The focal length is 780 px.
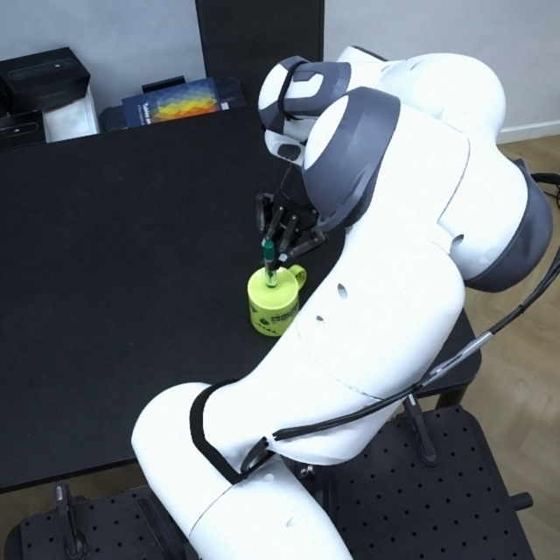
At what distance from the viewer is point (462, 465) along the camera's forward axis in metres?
1.10

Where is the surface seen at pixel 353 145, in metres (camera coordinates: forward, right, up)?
(0.585, 0.056, 0.101)

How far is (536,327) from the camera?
217.0 cm

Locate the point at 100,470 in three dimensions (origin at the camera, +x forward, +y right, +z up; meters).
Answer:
(1.252, -0.289, -0.306)

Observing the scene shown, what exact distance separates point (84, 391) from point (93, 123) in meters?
0.82

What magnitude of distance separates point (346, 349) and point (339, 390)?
0.03 m

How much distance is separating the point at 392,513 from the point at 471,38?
1.48m

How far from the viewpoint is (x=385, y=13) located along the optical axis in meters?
1.99

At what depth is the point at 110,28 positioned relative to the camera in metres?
1.88

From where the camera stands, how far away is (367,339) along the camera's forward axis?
1.859 ft

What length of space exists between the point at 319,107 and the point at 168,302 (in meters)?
0.65

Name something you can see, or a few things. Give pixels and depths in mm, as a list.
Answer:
- black box (17,96): 1760 mm

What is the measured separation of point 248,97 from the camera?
7.077ft

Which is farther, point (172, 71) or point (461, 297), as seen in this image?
point (172, 71)

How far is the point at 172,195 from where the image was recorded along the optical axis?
4.935 ft

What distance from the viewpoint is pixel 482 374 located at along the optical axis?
2.10 metres

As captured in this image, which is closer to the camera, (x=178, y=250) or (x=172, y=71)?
(x=178, y=250)

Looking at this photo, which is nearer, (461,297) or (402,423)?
(461,297)
